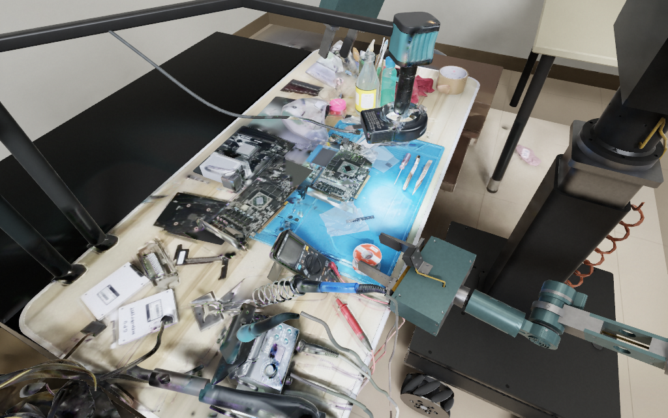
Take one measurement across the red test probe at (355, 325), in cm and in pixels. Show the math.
Physical size ≈ 11.1 cm
Edge pixels: (334, 295), (372, 348)
Apparent size = √((372 − 334)² + (348 − 295)²) = 65 px
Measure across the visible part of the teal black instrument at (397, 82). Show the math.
Physical size ≈ 19.8 cm
Edge pixels: (390, 141), (407, 12)
Apparent size = √((407 − 390)² + (141 − 12)²) = 130 px
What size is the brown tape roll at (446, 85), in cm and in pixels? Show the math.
Physical size ≈ 8.8 cm
Edge pixels: (437, 76), (466, 83)
Apparent size = √((466 − 437)² + (83 − 76)²) = 30 px
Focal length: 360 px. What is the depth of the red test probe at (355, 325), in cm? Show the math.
Depth = focal length × physical size ÷ apparent size = 360 × 11.1 ÷ 65 = 61.5 cm
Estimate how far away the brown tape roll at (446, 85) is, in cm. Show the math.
Depth = focal length × physical size ÷ apparent size = 360 × 8.8 ÷ 30 = 105.6 cm
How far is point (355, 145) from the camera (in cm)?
91.8
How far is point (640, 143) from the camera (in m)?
0.620
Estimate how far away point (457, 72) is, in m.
1.124
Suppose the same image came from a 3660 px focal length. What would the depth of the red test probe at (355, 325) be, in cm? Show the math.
Depth = focal length × physical size ÷ apparent size = 3660 × 11.1 ÷ 65 = 625.0 cm
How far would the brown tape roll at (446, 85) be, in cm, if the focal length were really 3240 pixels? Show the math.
Depth = focal length × physical size ÷ apparent size = 3240 × 8.8 ÷ 30 = 950.4 cm
